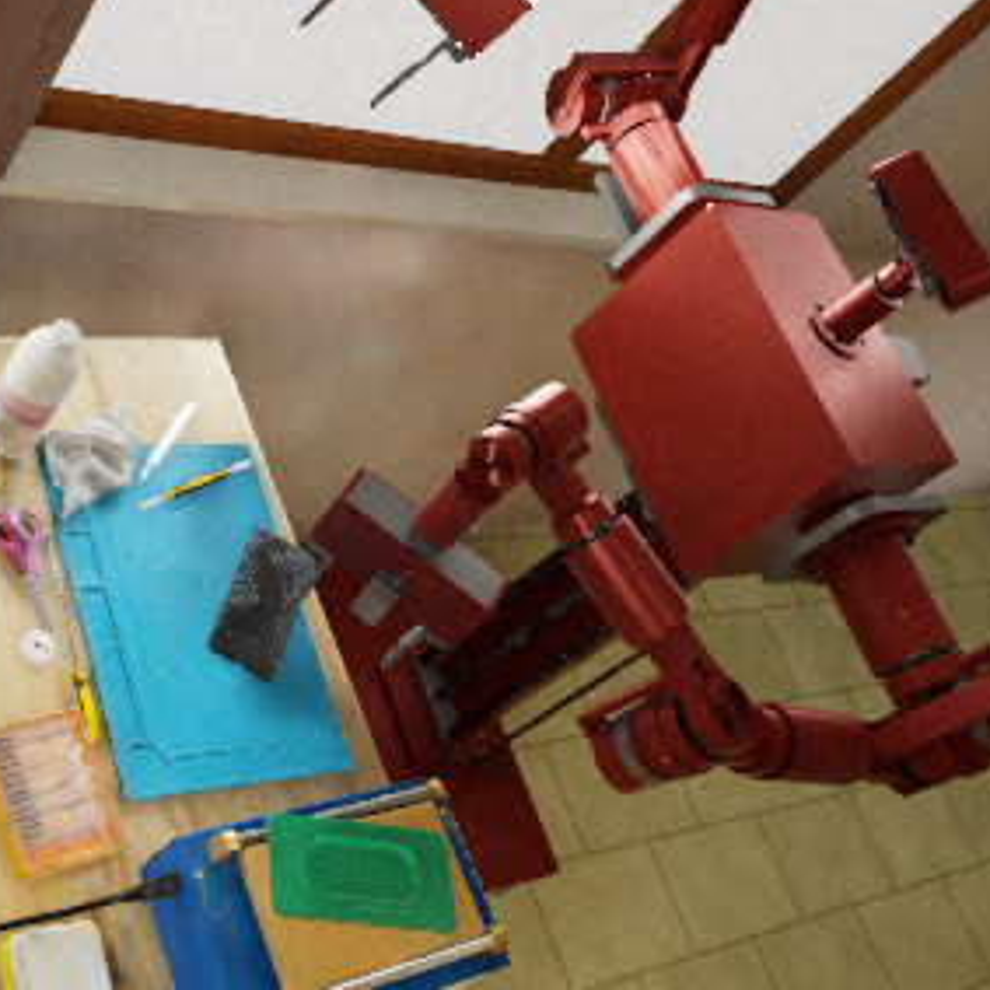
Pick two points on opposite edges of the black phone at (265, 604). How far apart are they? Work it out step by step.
Physical span ~ 7.1 cm
Edge pixels: (231, 590), (297, 617)
Span in the image = sqrt((297 - 231)**2 + (617 - 590)**2) = 71 px
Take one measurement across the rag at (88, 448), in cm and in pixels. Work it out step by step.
Physical span ~ 7.0 cm
Edge pixels: (77, 423), (106, 489)
Span in the image = sqrt((106 - 77)**2 + (489 - 423)**2) = 72 px
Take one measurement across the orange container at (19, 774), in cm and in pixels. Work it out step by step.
Physical span ~ 12.2 cm
Edge pixels: (22, 720), (73, 863)
Span in the image = sqrt((73 - 22)**2 + (863 - 720)**2) = 152 px
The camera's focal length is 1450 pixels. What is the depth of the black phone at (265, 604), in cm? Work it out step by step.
Depth = focal length * physical span / span in the image = 1450 * 7.1 / 71 = 145.0 cm
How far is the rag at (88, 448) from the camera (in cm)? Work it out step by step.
Depth = focal length * physical span / span in the image = 1450 * 7.0 / 72 = 141.0 cm
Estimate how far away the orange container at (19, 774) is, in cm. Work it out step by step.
Depth = focal length * physical span / span in the image = 1450 * 12.2 / 152 = 116.4 cm
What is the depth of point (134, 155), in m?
1.567
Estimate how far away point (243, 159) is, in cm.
165.6
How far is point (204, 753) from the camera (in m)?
1.279
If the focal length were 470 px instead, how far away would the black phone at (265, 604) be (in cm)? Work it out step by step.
Depth = focal length * physical span / span in the image = 470 * 7.1 / 71 = 47.0 cm
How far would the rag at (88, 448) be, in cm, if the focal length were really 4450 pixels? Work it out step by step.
Depth = focal length * physical span / span in the image = 4450 * 7.0 / 72 = 432.6 cm
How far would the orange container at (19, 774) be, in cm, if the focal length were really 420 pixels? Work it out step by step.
Depth = focal length * physical span / span in the image = 420 * 12.2 / 152 = 33.7 cm
